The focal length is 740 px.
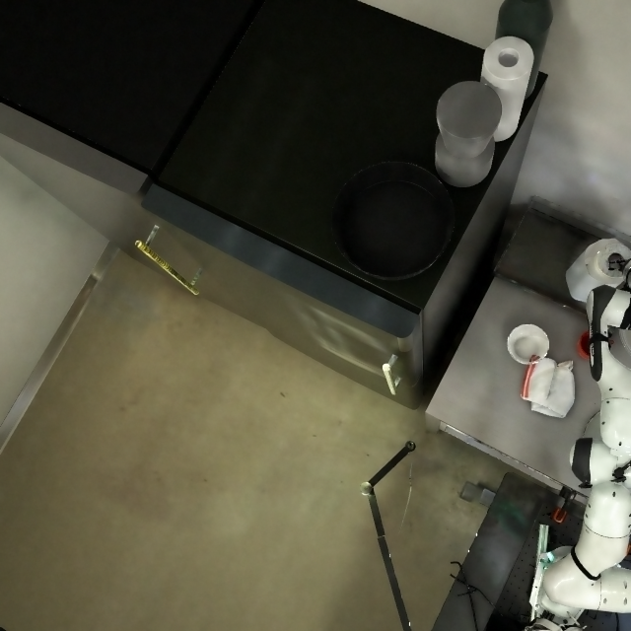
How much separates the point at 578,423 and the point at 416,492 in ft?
3.563

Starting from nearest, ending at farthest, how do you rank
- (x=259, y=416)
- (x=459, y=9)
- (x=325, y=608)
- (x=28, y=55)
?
(x=459, y=9), (x=28, y=55), (x=325, y=608), (x=259, y=416)

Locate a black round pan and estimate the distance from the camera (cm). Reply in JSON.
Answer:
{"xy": [399, 223], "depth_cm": 175.6}

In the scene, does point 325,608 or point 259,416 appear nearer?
point 325,608

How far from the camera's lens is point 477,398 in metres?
2.450

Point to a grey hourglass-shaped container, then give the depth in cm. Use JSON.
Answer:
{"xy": [470, 122], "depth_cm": 151.8}

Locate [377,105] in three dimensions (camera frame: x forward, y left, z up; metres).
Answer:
(1.836, -0.152, 0.517)

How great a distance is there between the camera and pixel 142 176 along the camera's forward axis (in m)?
1.880

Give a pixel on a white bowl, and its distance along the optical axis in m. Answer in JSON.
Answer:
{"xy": [537, 339], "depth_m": 2.439}

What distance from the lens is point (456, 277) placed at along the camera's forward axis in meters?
2.087

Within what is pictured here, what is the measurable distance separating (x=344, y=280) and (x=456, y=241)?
0.277m

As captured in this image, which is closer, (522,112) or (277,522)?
(522,112)

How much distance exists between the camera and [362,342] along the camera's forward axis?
6.728 feet

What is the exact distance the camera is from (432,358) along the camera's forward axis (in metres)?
2.681

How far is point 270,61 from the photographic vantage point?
1.906m

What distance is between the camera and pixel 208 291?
3137mm

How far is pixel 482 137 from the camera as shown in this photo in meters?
1.513

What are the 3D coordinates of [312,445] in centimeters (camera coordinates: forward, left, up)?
(341.1, 1.6, -59.4)

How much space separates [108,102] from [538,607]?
1877 mm

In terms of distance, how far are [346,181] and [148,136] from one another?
1.746ft

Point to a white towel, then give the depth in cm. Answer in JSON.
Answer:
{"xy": [544, 380], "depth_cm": 240.0}
